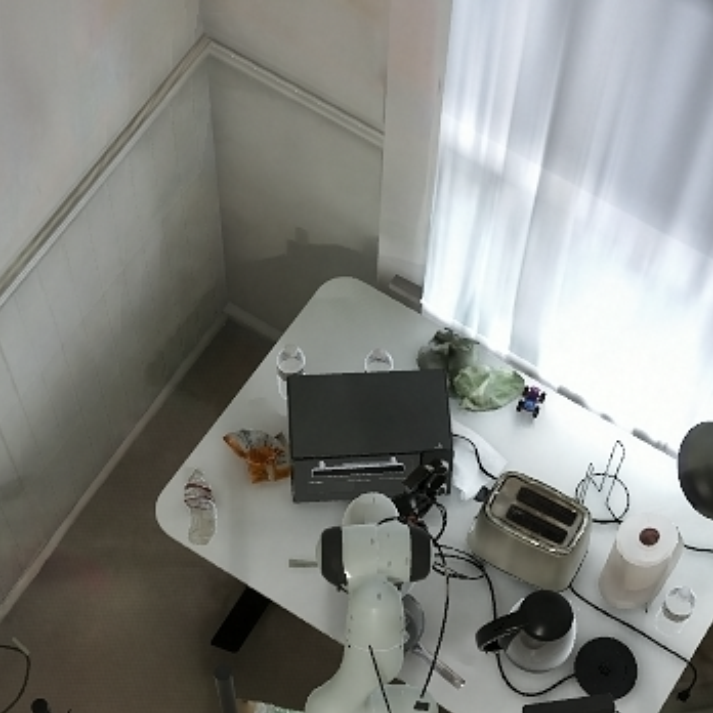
The real width of the toaster seen at (541, 535) is about 0.25 metres.
